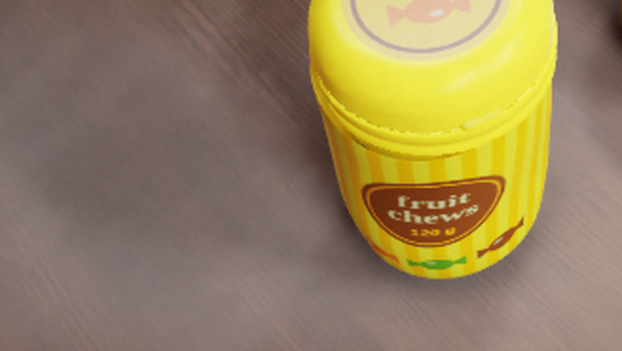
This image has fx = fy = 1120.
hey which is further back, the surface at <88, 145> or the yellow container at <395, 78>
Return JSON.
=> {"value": "surface at <88, 145>"}
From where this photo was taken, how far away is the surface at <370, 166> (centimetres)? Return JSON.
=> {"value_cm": 25.7}
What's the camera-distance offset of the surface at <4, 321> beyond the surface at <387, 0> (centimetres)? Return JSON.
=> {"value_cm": 8.7}
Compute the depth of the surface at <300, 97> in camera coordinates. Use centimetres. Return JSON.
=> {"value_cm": 35.3}
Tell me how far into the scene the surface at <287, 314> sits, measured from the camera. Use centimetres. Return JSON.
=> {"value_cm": 31.5}
